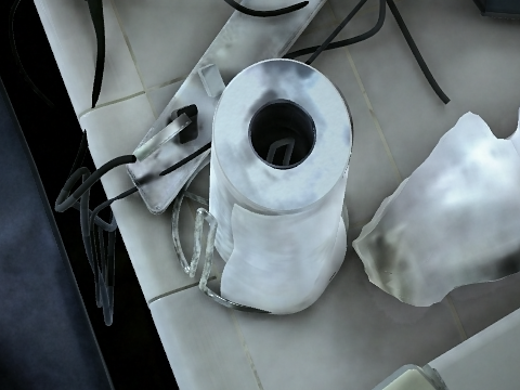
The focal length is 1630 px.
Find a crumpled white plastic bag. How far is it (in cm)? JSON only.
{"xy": [484, 235], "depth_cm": 117.4}
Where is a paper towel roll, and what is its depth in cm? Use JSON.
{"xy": [282, 261], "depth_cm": 106.9}
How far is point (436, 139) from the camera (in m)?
1.239
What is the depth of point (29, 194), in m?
1.535
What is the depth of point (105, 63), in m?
1.253
